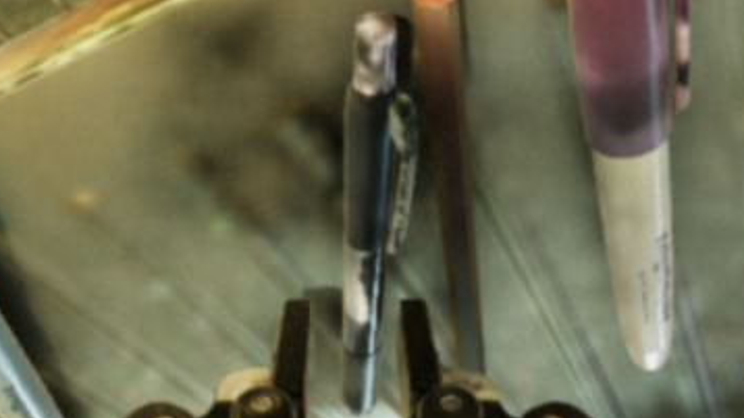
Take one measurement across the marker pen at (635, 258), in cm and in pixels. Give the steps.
Actual size ≈ 1.3 cm
Opposite edges: (609, 262), (670, 253)
Apparent size = √((670 − 609)² + (262 − 253)²) = 62 px
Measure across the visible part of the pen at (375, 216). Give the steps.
Actual size ≈ 1.4 cm
Opposite edges: (345, 216), (406, 217)
Apparent size = √((406 − 345)² + (217 − 216)²) = 61 px
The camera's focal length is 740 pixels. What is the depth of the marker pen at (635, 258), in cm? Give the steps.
Distance = focal length × actual size / apparent size = 740 × 1.3 / 62 = 15.5 cm
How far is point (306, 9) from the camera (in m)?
0.134
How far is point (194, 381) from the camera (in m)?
0.229
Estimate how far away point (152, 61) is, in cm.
14.2
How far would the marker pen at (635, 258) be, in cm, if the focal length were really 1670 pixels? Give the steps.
Distance = focal length × actual size / apparent size = 1670 × 1.3 / 62 = 35.0 cm
